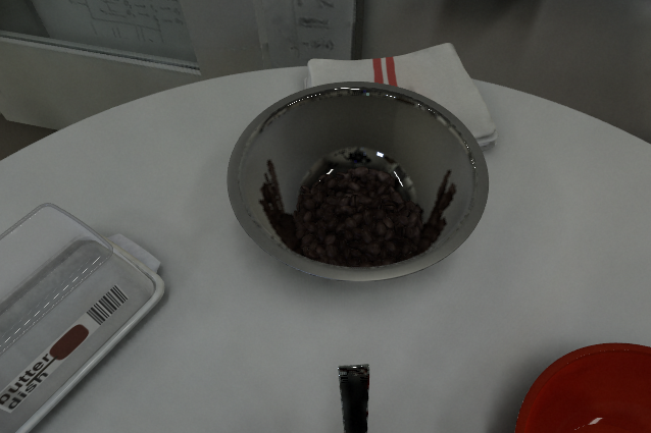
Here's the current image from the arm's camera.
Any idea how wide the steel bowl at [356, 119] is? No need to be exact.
About 20 centimetres
